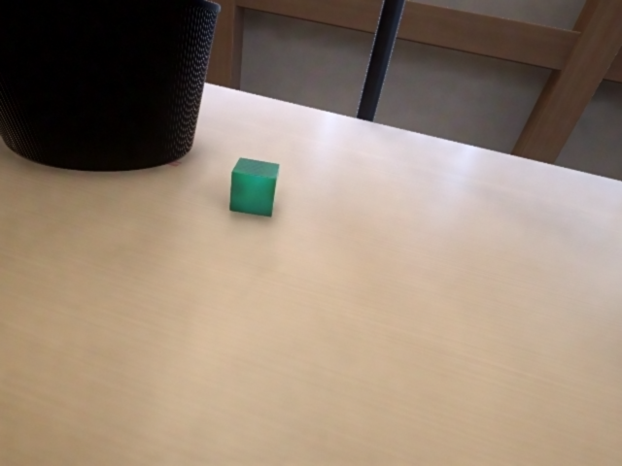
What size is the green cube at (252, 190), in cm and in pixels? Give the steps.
True span ≈ 2.7 cm
Opposite edges: (249, 213), (257, 160)
Apparent span = √((257 − 249)² + (213 − 160)²) = 54 px
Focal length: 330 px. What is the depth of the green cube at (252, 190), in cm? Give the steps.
Depth = focal length × true span ÷ apparent span = 330 × 2.7 ÷ 54 = 16.5 cm
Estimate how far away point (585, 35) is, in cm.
74.0
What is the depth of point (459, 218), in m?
0.198
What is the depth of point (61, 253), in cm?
11.3
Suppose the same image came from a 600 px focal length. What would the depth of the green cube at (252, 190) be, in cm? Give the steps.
Depth = focal length × true span ÷ apparent span = 600 × 2.7 ÷ 54 = 30.0 cm
